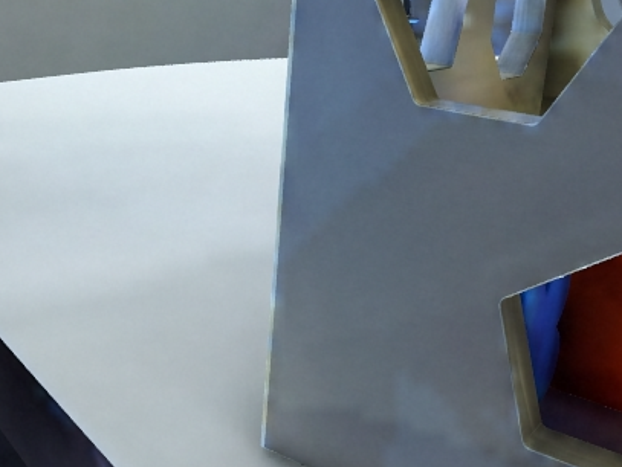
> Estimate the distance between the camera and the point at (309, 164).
About 174 millimetres from the camera.
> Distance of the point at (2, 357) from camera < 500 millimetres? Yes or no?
yes
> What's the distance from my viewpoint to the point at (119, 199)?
Roughly 369 millimetres from the viewpoint.
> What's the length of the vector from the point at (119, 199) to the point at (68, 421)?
About 175 millimetres.
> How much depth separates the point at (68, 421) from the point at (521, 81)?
By about 53 millimetres.
